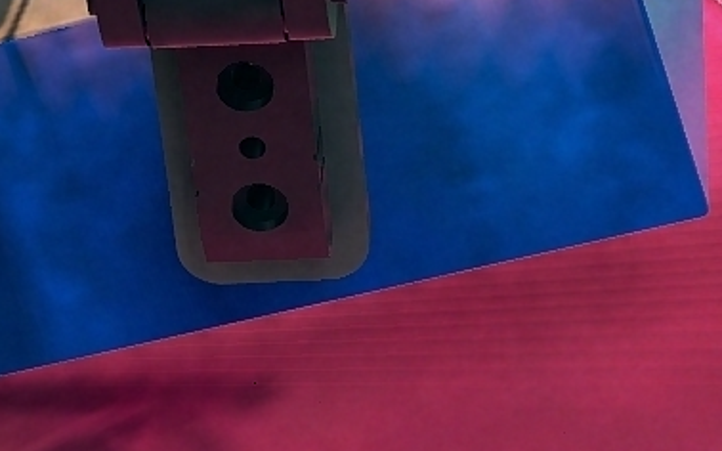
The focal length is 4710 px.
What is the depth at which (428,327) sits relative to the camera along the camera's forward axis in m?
0.583

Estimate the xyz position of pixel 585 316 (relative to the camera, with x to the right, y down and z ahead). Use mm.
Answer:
(27, 11, 574)

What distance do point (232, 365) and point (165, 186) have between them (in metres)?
0.059

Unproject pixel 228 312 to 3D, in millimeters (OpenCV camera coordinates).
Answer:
(-15, 10, 545)

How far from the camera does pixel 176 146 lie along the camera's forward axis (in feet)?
1.732

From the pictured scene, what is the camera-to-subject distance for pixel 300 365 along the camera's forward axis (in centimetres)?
58.4

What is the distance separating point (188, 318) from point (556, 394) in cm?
4.7

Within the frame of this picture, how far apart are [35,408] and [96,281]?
0.056 meters

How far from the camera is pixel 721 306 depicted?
1.858ft

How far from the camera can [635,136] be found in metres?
0.528

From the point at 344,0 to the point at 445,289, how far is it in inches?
4.06

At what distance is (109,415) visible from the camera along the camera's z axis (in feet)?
1.932

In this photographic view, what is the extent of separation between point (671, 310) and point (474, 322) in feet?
0.086

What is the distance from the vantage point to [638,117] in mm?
527

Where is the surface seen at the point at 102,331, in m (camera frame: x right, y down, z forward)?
(-0.030, 0.012, 0.547)

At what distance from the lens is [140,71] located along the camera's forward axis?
1.728ft

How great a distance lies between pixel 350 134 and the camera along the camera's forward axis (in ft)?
1.725
